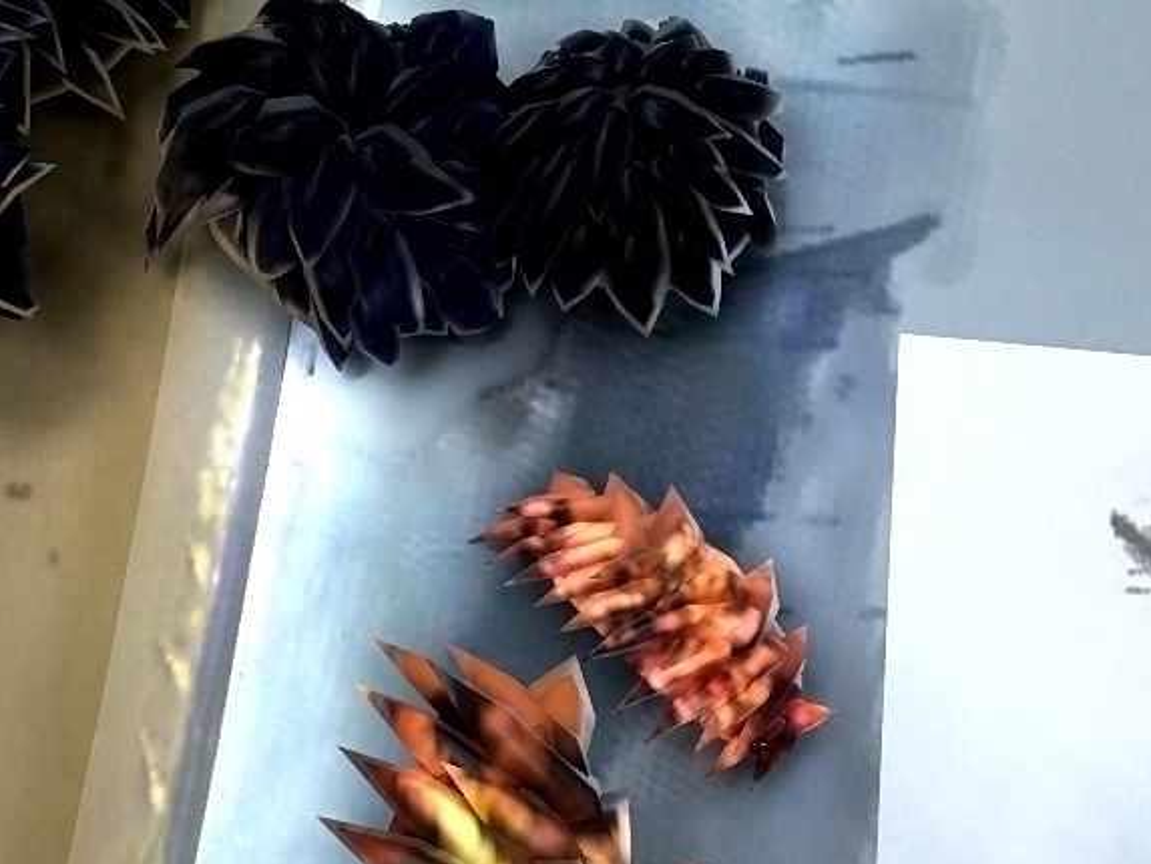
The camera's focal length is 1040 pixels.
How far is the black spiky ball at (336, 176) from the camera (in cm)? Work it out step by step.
Physical size ≈ 6.0 cm
Endpoints: (323, 349), (350, 6)
Apparent size = √((350 - 323)² + (349 - 6)²) = 344 px
Depth = focal length × physical size / apparent size = 1040 × 6.0 / 344 = 18.1 cm
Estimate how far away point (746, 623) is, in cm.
17.8
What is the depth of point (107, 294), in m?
0.208
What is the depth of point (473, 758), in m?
0.094
